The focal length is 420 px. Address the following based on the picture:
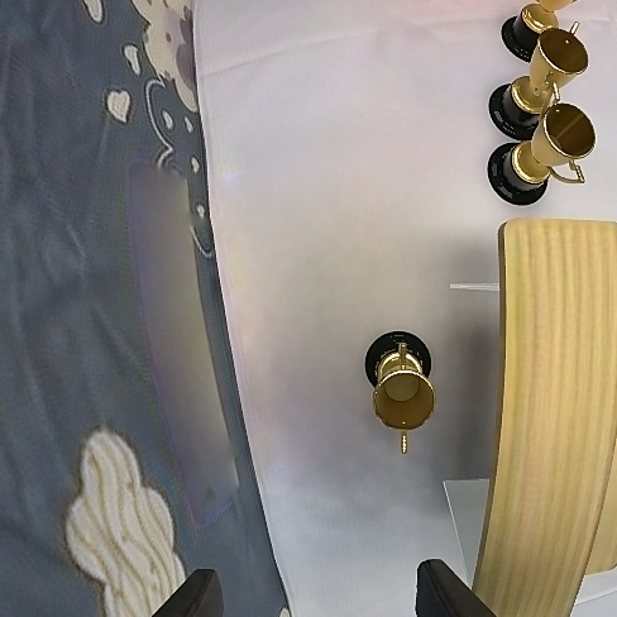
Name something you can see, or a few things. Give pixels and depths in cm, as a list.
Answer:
- gold trophy (410, 388): 23.4 cm

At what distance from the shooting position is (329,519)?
0.306 metres

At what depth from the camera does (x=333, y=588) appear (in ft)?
1.017

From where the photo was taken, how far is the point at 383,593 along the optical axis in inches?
11.89

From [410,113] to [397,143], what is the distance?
0.027m

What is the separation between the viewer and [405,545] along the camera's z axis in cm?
29.6

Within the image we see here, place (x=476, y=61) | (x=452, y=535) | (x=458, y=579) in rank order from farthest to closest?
(x=452, y=535)
(x=476, y=61)
(x=458, y=579)

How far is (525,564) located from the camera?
5.57 inches

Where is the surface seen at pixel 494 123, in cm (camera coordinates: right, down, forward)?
(13.7, -13.7, 26.5)

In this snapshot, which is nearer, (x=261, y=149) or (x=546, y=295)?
(x=546, y=295)

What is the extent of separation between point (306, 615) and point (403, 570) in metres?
0.107

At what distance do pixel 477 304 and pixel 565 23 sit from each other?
260mm

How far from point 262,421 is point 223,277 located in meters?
0.115

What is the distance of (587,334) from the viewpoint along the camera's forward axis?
134 millimetres

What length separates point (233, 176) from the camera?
0.998 ft

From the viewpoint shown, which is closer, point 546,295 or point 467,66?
point 546,295

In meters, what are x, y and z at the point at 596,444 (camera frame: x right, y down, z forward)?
(0.117, 0.054, 0.134)

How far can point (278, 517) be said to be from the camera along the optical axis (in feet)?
1.031
